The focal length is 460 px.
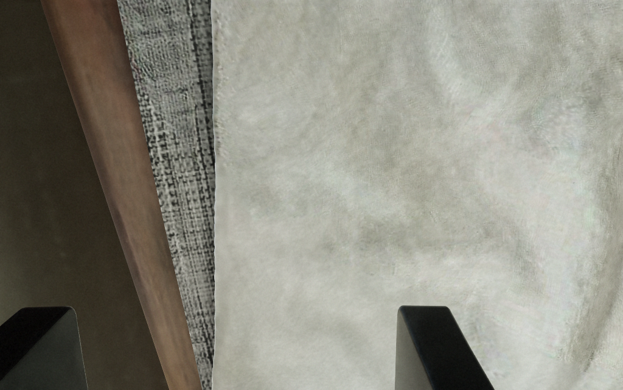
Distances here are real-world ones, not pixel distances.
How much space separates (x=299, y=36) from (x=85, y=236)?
23.4cm

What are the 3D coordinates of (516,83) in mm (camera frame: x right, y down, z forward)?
(77, -42, 175)

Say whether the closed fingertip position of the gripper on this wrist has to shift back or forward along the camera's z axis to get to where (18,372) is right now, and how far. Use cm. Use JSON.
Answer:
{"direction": "back", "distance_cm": 1.9}

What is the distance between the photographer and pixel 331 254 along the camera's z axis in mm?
205

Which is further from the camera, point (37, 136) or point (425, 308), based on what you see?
point (37, 136)

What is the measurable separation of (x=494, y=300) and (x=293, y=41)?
0.472 ft

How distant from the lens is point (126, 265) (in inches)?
15.06

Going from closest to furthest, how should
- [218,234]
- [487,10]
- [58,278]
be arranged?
[487,10], [218,234], [58,278]

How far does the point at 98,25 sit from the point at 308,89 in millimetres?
88

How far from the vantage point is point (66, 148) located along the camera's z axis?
1.060 ft

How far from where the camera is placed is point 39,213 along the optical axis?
282 millimetres

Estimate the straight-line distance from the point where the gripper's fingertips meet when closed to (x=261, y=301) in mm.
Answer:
131

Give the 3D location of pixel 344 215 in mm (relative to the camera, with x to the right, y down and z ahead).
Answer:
(14, 9, 202)

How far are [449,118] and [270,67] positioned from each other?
7.4cm

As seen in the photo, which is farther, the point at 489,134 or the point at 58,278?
the point at 58,278

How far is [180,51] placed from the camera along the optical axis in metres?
0.18

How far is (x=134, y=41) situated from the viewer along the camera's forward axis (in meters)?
0.18

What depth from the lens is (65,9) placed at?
183 mm

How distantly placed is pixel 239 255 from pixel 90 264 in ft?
0.61

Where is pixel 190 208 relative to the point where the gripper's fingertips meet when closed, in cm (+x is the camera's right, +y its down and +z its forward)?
(-4.2, -1.9, 12.8)

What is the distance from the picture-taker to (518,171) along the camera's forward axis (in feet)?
0.62

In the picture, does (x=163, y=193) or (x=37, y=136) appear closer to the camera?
(x=163, y=193)

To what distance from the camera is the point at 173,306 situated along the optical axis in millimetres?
219

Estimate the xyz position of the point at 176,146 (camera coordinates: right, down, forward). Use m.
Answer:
(-0.057, -0.020, 0.194)

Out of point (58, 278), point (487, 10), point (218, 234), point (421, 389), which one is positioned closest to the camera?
point (421, 389)

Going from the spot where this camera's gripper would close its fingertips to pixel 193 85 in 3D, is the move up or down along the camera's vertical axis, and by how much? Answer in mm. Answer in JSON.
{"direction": "up", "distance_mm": 69}

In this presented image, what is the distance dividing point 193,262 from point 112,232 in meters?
0.19
